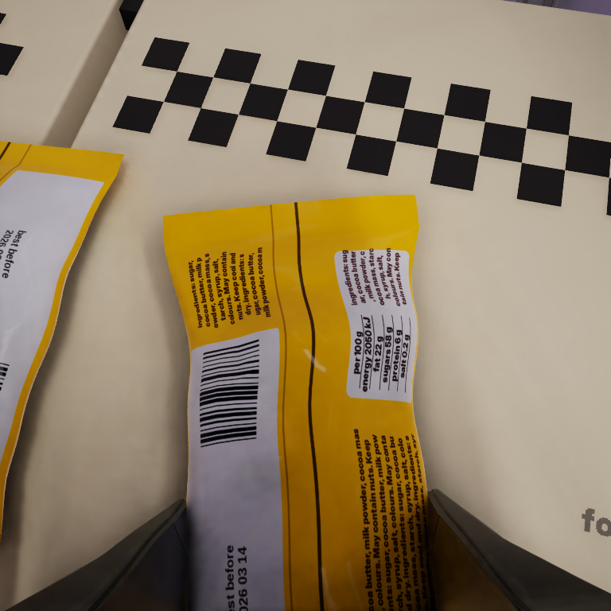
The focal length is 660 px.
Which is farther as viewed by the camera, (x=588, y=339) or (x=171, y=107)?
(x=171, y=107)

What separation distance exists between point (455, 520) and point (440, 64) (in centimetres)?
14.8

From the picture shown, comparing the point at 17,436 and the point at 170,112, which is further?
the point at 170,112

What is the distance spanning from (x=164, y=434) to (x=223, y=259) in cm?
4.5

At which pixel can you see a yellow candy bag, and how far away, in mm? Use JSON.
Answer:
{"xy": [254, 280], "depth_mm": 159}

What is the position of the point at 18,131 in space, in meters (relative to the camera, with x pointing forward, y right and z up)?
(0.205, -0.089, 0.054)

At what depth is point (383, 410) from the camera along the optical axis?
14.3 cm

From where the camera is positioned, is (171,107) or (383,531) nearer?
(383,531)

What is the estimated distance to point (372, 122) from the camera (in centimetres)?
20.1

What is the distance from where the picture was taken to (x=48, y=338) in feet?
0.529

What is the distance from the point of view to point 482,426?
160 mm

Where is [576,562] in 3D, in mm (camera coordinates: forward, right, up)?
(146, 60, -57)

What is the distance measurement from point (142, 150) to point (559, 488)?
0.148 meters

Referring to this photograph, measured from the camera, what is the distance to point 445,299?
17.5 centimetres

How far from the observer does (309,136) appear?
199 mm

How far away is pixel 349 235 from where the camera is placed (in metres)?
0.164

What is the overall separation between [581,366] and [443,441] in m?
0.041

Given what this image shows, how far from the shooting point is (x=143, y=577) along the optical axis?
4.25 inches
